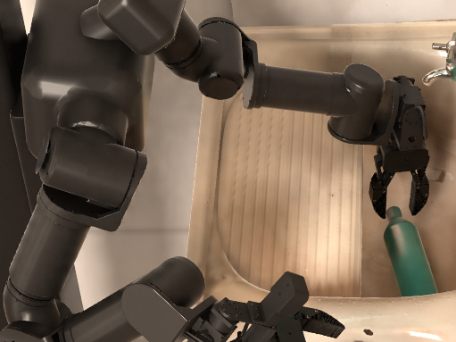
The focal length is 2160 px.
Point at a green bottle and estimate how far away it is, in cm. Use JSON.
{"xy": [422, 280], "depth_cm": 373.2}
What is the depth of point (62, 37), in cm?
316.4
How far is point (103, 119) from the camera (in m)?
3.09
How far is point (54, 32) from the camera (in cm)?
317.1
